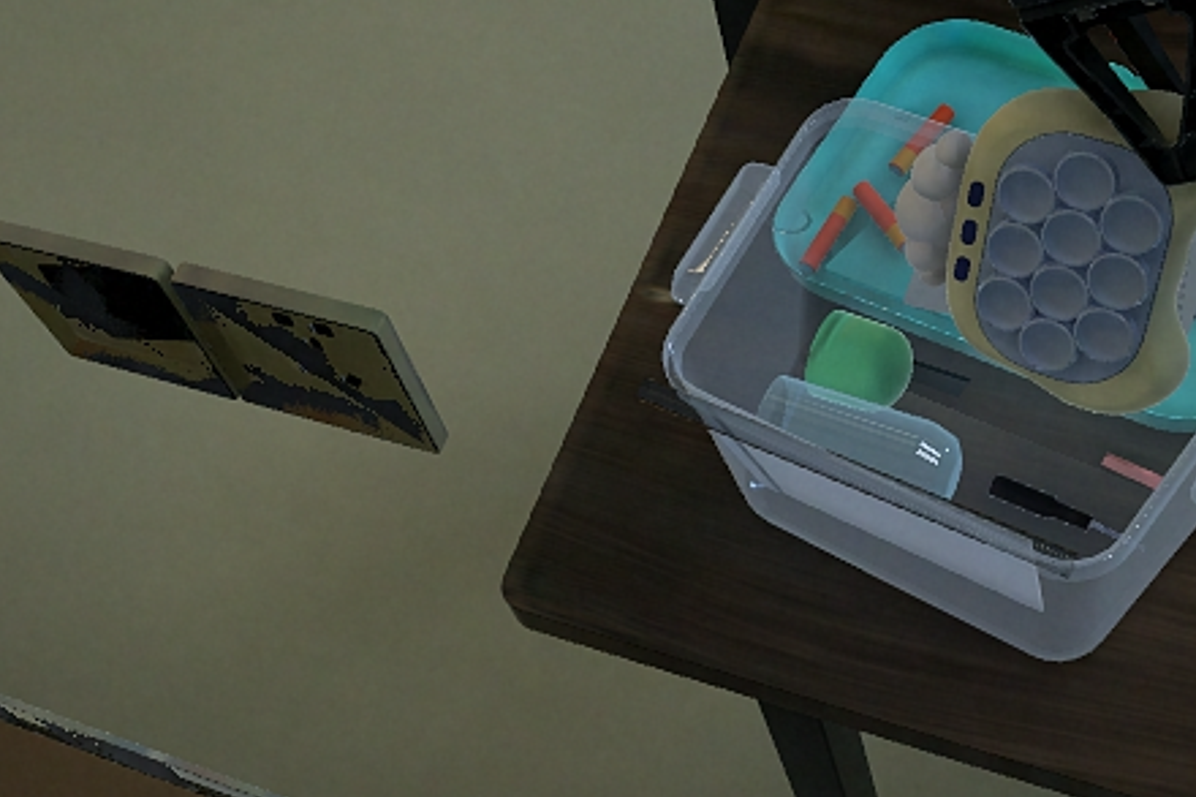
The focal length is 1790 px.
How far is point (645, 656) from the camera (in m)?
0.825
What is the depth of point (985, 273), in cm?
64.8
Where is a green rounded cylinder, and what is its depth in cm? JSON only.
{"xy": [852, 363], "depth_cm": 80.5}
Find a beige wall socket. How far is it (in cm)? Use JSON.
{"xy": [379, 384], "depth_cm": 63.9}
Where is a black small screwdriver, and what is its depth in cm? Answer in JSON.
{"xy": [1039, 507], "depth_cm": 78.1}
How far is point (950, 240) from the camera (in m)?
0.658
